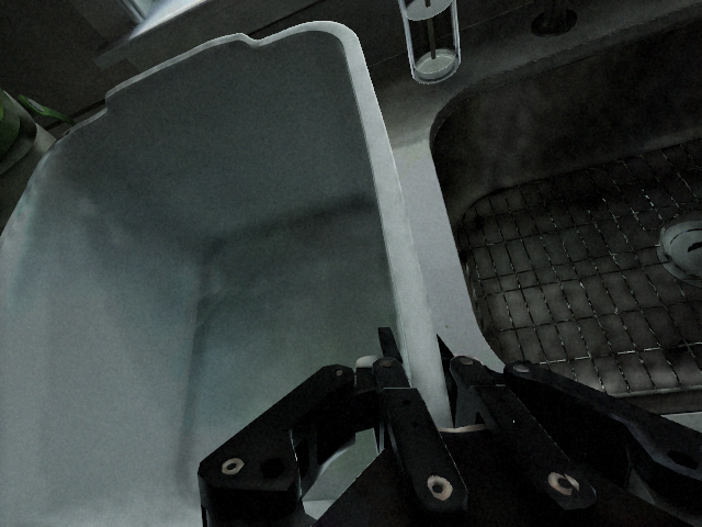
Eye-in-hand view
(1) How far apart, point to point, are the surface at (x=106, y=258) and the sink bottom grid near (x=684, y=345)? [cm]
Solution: 68.3 centimetres
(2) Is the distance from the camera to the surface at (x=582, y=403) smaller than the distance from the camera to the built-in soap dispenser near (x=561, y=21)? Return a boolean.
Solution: true
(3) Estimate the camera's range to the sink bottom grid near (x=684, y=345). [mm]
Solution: 409 millimetres
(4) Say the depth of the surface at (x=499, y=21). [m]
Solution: 0.459 metres
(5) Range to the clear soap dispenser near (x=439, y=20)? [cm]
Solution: 37.9 centimetres
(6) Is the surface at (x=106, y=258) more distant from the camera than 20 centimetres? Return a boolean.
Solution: true
